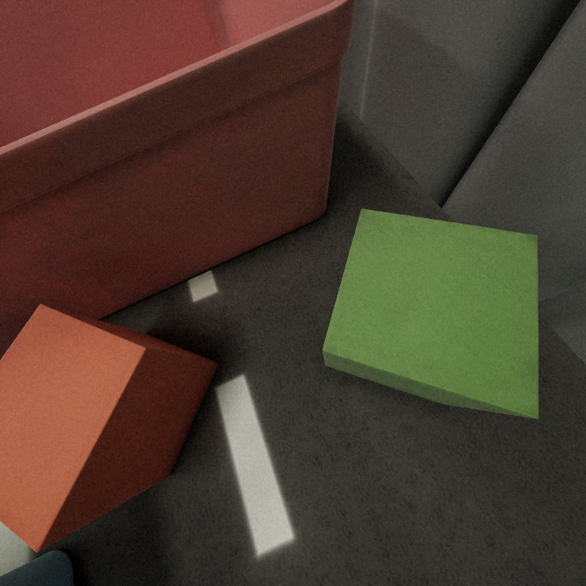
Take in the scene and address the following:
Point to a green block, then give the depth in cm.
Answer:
[458,324], 7.3 cm

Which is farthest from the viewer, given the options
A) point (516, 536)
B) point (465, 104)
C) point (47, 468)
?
point (465, 104)

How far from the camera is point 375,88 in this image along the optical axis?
0.564 feet

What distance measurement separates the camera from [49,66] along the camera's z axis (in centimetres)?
20.5

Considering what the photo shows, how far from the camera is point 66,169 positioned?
76 mm

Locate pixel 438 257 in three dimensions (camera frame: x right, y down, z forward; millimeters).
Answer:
(52, -13, 82)

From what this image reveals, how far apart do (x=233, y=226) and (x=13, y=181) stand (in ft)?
0.271

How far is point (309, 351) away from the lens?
13.6cm

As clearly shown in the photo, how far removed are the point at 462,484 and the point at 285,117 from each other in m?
0.177

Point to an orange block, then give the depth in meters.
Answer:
[116, 442], 0.084 meters

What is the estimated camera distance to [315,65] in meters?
0.080

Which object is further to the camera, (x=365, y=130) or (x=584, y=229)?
(x=365, y=130)

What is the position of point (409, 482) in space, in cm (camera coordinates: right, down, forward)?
(5.4, 8.8, 10.8)

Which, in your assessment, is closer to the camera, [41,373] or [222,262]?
[41,373]

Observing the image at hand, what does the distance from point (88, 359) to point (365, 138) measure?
0.765ft

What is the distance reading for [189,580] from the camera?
106 mm

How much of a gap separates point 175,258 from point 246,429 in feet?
0.349

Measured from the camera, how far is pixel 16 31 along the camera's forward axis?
186mm

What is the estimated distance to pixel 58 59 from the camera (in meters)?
0.204
